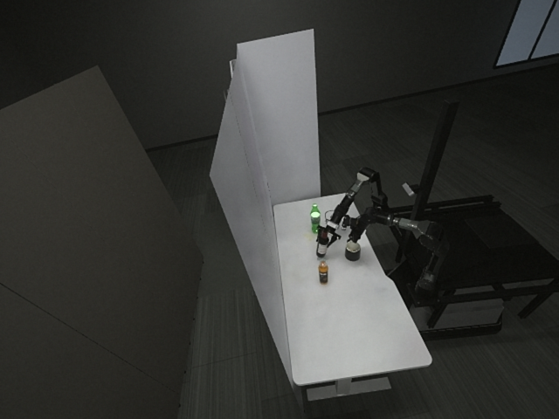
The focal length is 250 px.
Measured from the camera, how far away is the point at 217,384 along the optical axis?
1751 mm

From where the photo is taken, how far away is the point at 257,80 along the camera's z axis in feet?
4.563

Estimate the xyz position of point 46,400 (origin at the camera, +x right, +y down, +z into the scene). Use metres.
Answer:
(-0.803, 0.659, 0.857)

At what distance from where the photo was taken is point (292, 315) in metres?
1.284

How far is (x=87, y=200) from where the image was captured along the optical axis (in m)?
1.188

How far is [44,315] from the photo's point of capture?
896mm

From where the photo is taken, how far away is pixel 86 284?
1.097 m

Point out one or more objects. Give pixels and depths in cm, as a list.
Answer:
- black mug (353,258): 145.1 cm
- dark red wine bottle (321,238): 135.7 cm

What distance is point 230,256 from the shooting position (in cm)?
261.0

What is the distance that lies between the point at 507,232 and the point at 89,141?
2.318m

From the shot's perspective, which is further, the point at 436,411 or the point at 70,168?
the point at 436,411

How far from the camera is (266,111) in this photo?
1.506 m

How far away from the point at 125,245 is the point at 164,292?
0.503 metres

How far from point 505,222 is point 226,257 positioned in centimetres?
224.8

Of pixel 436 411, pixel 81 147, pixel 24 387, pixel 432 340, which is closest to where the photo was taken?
pixel 24 387

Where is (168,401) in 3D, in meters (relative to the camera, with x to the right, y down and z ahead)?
(-0.697, 1.200, 1.553)

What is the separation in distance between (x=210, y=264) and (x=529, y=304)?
2456 mm

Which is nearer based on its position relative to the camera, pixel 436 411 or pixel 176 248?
pixel 436 411
